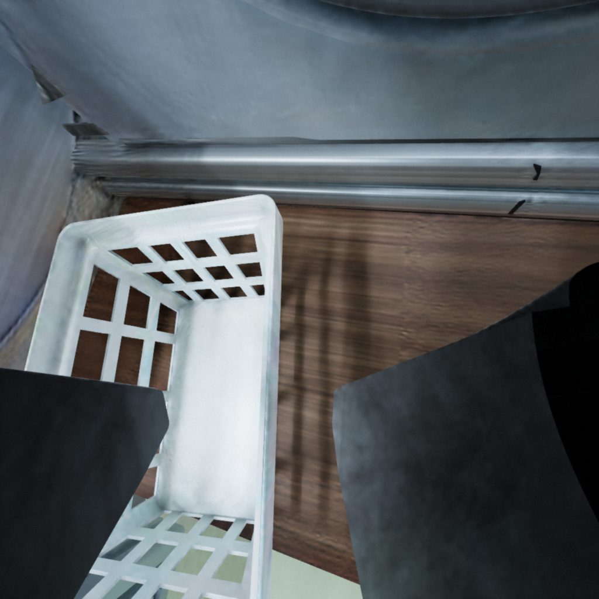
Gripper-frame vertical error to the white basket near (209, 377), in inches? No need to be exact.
2 down
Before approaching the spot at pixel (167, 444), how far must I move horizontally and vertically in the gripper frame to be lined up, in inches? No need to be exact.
2 left, 3 down
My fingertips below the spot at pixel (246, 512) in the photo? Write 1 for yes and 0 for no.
0
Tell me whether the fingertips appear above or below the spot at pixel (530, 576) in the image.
above
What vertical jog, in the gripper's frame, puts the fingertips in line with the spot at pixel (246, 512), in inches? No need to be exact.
4 down
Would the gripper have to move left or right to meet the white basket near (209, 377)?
left
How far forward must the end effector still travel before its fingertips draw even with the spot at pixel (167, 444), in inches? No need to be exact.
2
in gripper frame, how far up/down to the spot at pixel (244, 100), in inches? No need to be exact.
3 up
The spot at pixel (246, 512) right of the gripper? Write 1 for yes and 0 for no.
0
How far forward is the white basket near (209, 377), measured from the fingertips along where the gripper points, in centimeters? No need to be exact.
7
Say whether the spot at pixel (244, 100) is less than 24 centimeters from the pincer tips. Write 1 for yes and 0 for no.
1
